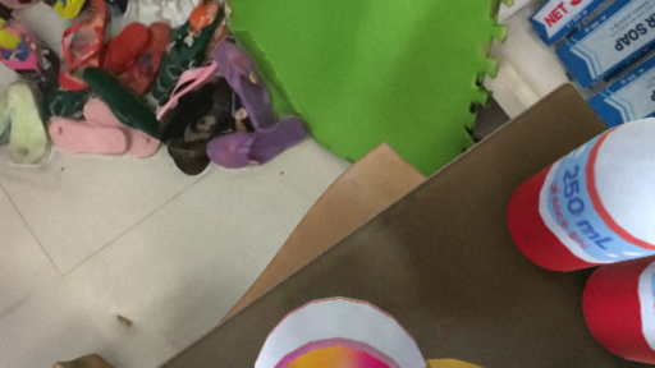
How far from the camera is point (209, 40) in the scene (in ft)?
4.065

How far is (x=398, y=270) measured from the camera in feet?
0.832

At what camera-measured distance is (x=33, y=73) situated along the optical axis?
1228 millimetres

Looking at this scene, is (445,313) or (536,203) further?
(445,313)

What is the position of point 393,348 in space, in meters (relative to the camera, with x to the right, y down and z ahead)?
(0.013, 0.033, 0.113)

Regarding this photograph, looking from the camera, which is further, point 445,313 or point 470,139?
point 470,139

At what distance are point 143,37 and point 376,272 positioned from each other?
116.3 cm

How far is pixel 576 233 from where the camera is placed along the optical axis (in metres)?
0.207

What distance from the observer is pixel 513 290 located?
0.254 meters

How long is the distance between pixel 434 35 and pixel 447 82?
0.274ft

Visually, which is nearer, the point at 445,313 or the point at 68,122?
the point at 445,313

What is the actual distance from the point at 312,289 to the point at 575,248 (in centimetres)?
11.1

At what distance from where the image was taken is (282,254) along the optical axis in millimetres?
462

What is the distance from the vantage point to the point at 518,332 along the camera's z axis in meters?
0.251

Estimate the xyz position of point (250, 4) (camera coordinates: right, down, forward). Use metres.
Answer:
(-0.160, -0.371, 1.146)

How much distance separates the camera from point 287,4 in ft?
3.365
